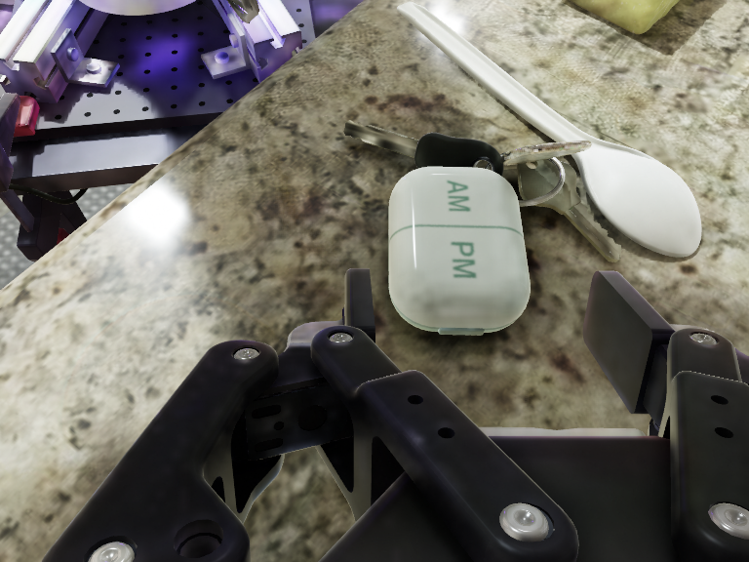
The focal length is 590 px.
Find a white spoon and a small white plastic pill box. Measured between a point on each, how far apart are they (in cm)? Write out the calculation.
White spoon: pixel (674, 229), depth ≈ 20.6 cm
Small white plastic pill box: pixel (442, 215), depth ≈ 19.0 cm
Offset in the image plane ≈ 8.3 cm
Depth offset = 20.6 - 19.0 = 1.6 cm
Distance = sqrt(offset in the image plane^2 + depth offset^2) = sqrt(8.3^2 + 1.6^2) = 8.5 cm
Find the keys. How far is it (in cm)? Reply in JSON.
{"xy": [561, 190], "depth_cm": 21.7}
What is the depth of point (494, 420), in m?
0.18
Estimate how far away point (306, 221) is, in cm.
21.4
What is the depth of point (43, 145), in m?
0.53
